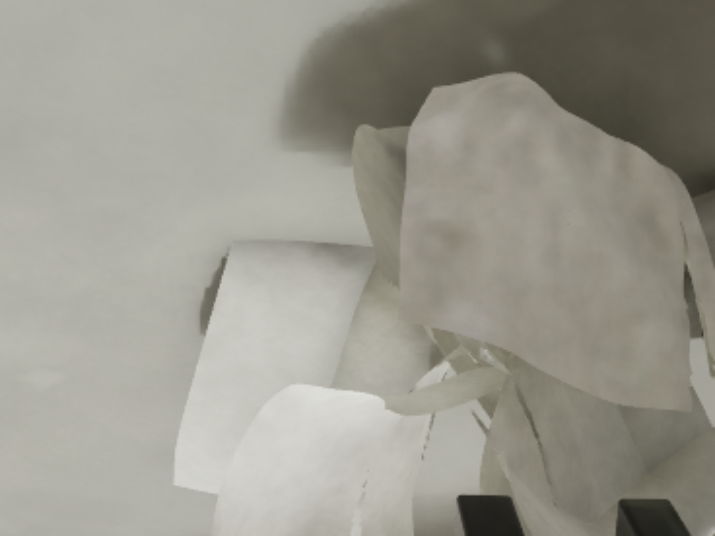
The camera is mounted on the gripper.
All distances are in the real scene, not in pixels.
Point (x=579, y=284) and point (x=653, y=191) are 2.4 cm apart.
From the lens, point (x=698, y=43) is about 19.4 cm away.
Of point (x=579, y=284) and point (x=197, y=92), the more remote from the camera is point (x=197, y=92).
